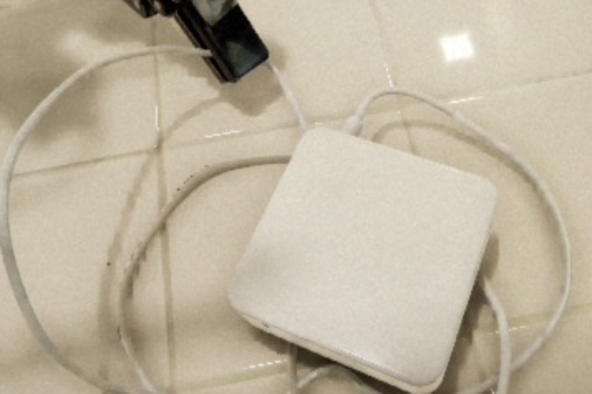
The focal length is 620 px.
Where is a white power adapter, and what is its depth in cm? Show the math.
Position in the image: (365, 211)
Opposite edges: (270, 198), (472, 288)
Size in the image = sqrt((472 - 270)^2 + (288 - 198)^2) = 221 px
Physical size ≈ 7.9 cm
Depth = focal length * physical size / size in the image = 620 * 7.9 / 221 = 22.2 cm
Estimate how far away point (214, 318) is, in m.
0.240
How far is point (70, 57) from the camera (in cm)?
31.0
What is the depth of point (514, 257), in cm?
24.7
